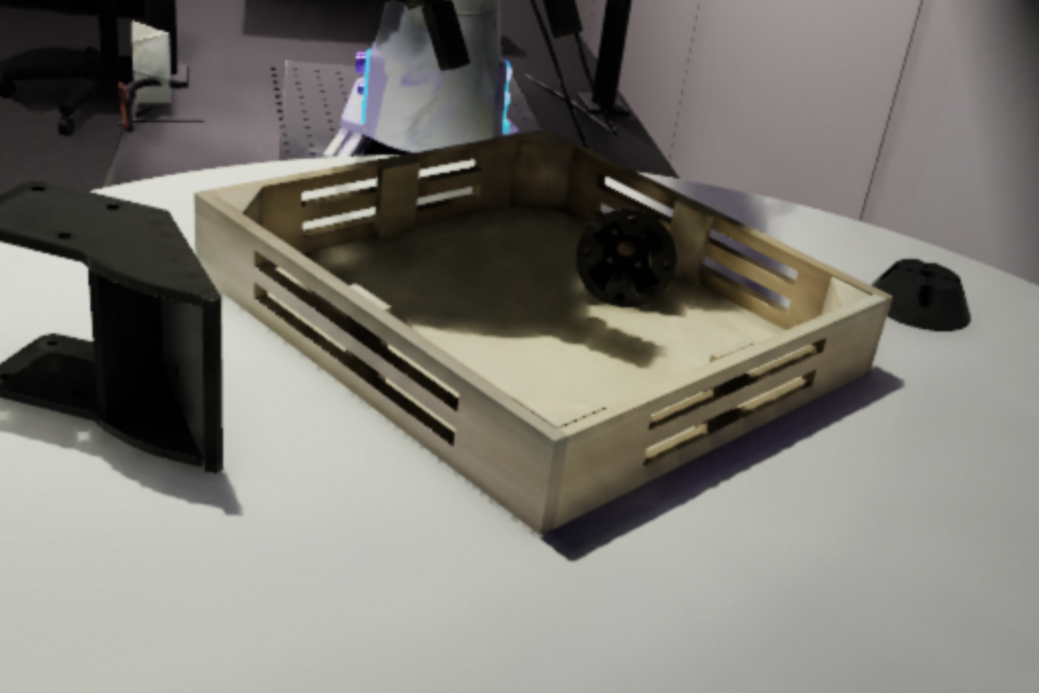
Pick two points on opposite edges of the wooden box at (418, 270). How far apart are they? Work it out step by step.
Physical span ≈ 32.8 cm
Endpoints: (239, 183), (750, 431)
Span in pixels = sqrt((750 - 239)^2 + (431 - 183)^2) = 568 px
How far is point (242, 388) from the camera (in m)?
0.60
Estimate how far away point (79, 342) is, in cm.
60.8
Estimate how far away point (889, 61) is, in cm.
223.5
